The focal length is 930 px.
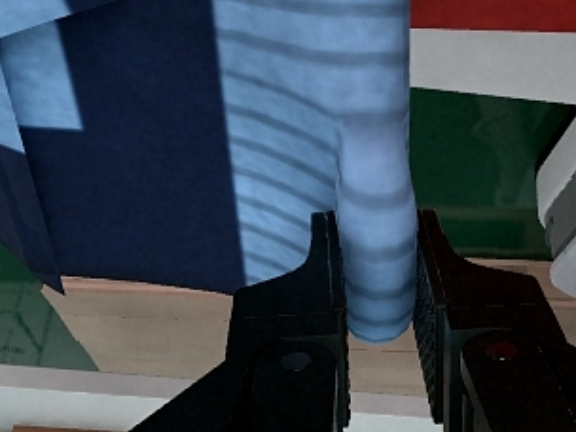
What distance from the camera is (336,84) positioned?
0.147 meters

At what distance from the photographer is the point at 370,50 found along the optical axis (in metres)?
0.146

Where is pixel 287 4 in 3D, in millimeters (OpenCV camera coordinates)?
(0, -34, 148)

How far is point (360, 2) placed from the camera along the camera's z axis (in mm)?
145

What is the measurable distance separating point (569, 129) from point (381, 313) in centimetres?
144.5

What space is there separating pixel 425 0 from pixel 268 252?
0.247 ft

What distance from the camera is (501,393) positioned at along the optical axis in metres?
0.107

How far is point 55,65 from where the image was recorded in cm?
17.1

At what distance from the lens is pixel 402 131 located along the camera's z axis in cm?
14.6

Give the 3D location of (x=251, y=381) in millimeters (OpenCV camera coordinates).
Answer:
(-4, 21, 118)

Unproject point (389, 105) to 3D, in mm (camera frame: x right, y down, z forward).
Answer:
(16, -18, 147)

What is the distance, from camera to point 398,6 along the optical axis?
0.144 meters

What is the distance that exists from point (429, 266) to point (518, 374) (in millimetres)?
29

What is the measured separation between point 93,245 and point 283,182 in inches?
2.05

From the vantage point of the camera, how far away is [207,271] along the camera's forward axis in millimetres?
196

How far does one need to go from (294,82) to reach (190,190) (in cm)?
4.1

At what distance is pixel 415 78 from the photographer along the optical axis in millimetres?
338
